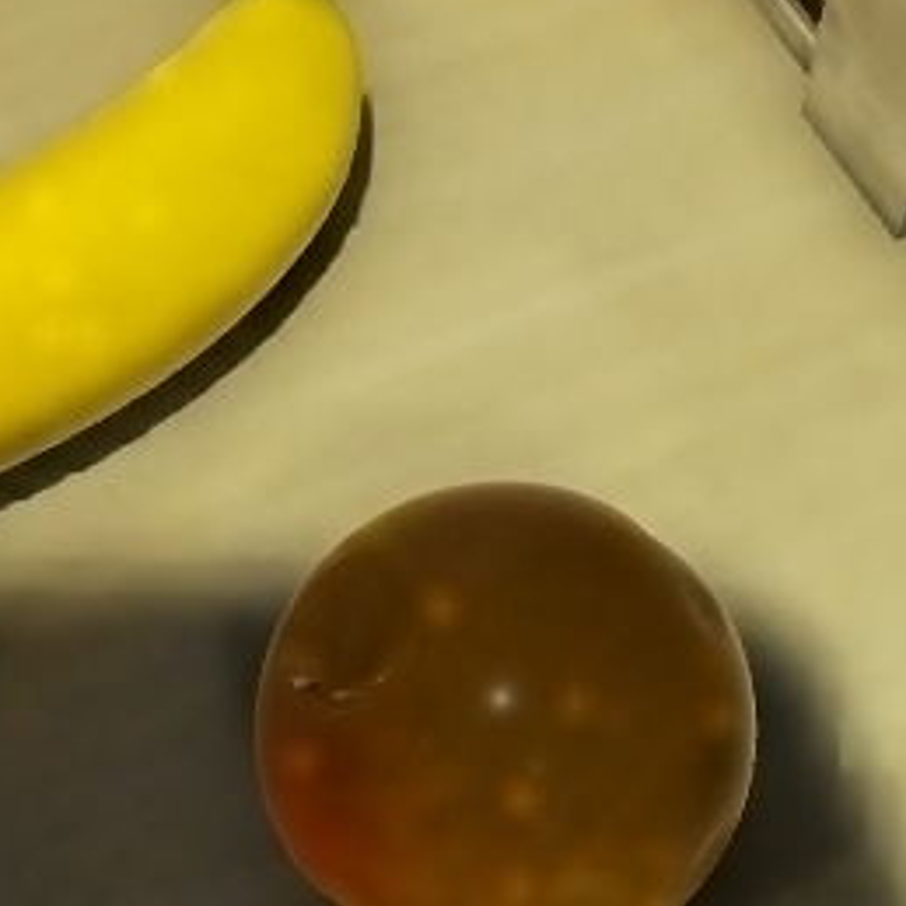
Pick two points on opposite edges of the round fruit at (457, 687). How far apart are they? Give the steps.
Real span ≈ 5.9 cm
Opposite edges: (317, 567), (695, 891)
Apparent span = √((695 − 317)² + (891 − 567)²) = 498 px
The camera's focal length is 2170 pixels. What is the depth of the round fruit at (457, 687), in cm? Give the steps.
Depth = focal length × real span ÷ apparent span = 2170 × 5.9 ÷ 498 = 25.7 cm
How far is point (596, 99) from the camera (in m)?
0.356
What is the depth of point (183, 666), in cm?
29.7
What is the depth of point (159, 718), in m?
0.293
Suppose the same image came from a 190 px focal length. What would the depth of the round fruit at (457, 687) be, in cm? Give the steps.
Depth = focal length × real span ÷ apparent span = 190 × 5.9 ÷ 498 = 2.3 cm
